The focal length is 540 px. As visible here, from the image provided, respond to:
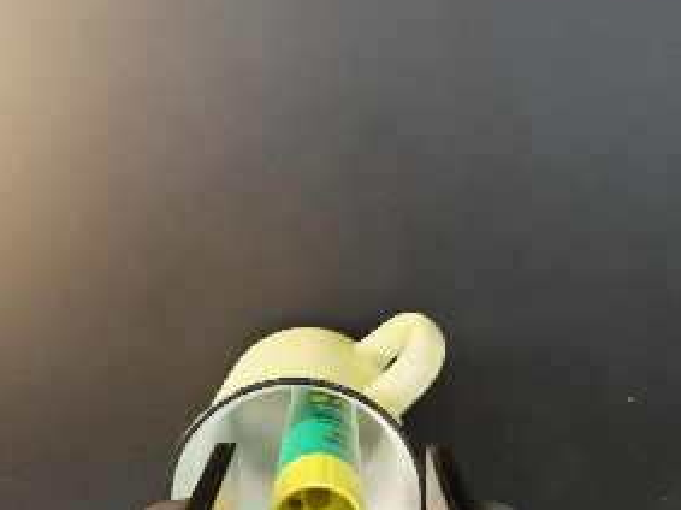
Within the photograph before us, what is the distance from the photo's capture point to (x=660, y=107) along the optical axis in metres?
0.26

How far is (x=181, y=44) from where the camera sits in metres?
0.26

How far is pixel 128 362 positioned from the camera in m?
0.28

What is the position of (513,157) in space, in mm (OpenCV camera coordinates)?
(87, -50, 267)

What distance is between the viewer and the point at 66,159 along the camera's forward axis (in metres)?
0.27

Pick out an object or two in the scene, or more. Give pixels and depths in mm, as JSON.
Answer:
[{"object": "green glue stick", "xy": [330, 479], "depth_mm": 165}]

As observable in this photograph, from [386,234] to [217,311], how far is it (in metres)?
0.10

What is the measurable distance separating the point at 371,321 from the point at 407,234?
48 millimetres

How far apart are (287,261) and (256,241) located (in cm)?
1.9

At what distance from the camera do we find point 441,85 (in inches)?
10.30

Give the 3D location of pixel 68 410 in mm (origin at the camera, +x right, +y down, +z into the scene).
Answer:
(-141, 80, 287)

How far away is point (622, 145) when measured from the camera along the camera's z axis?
0.27 metres

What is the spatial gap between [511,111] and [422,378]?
0.14m

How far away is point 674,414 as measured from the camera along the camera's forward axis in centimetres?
28.9

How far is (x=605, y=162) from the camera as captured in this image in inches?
10.56
